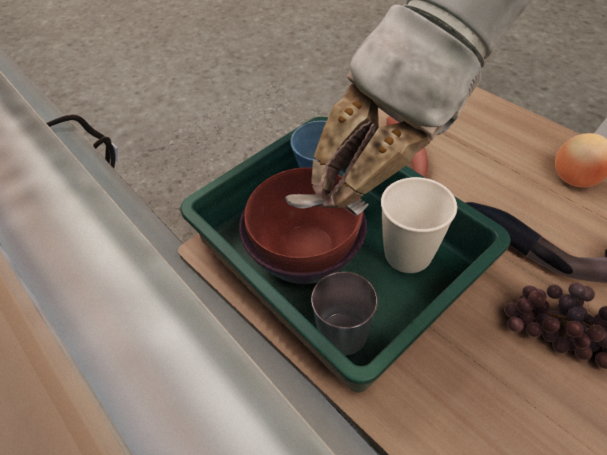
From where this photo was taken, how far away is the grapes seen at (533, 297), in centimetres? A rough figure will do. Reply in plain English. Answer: 57 centimeters or so.
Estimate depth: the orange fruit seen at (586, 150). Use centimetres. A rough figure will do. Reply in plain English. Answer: The camera is 70 centimeters from the orange fruit seen at (586, 150).
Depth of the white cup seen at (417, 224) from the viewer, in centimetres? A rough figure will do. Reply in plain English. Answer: Its depth is about 67 centimeters.
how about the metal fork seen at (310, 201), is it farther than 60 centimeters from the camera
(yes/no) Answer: no
